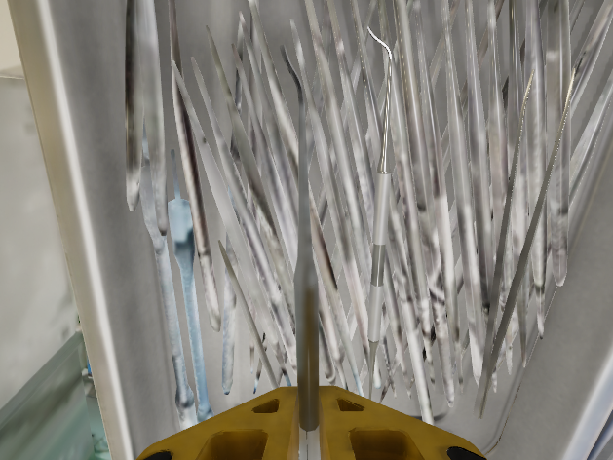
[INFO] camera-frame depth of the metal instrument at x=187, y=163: 5 inches
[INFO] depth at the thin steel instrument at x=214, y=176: 5 inches
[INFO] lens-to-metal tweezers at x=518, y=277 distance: 5 inches
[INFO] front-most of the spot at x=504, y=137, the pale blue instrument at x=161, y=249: the spot at x=504, y=137
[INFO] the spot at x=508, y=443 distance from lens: 7 inches
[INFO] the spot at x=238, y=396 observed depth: 7 inches
